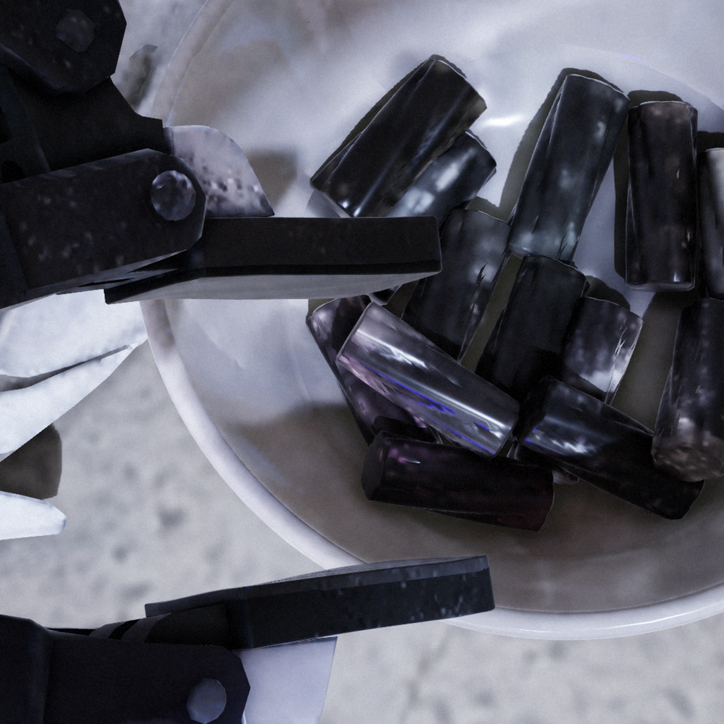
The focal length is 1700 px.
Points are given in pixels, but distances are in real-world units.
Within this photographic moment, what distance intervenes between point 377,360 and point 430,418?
0.017m

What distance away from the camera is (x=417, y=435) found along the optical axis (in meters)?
0.360

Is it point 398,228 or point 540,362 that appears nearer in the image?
point 398,228

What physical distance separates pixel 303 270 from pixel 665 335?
194mm

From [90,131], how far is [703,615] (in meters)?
0.154

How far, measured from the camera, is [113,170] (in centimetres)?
17.9

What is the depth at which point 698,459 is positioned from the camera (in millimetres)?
344

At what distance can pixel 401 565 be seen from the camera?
20.5cm

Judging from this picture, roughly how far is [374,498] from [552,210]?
0.076 m

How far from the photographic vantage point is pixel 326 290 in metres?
0.217

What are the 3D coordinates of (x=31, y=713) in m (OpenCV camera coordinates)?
(-0.032, 0.034, 0.164)

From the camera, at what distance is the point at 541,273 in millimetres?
370

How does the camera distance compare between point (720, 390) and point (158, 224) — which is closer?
point (158, 224)

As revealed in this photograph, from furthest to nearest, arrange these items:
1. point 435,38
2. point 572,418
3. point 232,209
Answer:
1. point 435,38
2. point 572,418
3. point 232,209

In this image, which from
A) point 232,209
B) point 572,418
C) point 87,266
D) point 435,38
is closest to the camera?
point 87,266

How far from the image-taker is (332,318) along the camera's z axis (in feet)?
1.203

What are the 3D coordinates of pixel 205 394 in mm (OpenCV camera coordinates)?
(-29, 6, 318)

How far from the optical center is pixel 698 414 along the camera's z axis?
1.132 ft

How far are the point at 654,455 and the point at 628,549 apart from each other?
0.021 m

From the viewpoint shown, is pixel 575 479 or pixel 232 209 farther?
pixel 575 479

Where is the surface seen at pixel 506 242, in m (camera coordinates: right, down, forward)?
(0.032, -0.026, 0.375)

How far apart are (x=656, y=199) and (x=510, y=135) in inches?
1.58

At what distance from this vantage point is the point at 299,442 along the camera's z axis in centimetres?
34.9
